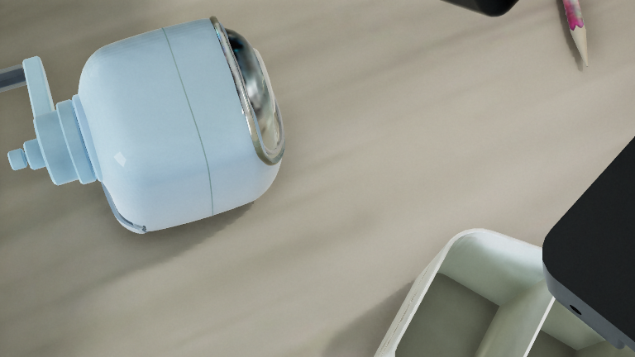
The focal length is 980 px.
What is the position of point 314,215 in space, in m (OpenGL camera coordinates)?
(-0.001, -0.016, -0.430)

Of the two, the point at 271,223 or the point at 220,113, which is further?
the point at 271,223

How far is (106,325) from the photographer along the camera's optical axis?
1.343 feet

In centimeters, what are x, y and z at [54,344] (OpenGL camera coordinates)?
(-10.9, -6.9, -40.5)

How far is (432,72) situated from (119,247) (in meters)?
0.16

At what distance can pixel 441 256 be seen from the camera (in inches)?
14.06

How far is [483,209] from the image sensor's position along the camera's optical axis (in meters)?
0.44

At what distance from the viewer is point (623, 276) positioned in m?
0.15

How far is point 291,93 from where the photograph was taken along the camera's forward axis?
446 millimetres

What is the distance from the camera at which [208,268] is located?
16.52 inches

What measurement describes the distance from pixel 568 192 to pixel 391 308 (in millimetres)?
99

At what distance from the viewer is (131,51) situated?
1.150 ft

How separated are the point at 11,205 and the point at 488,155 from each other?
212 mm

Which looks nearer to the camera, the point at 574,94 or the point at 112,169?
the point at 112,169

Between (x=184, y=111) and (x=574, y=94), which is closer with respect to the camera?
(x=184, y=111)

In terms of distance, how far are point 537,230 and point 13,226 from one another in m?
0.23

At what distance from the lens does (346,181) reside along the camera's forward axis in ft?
1.43
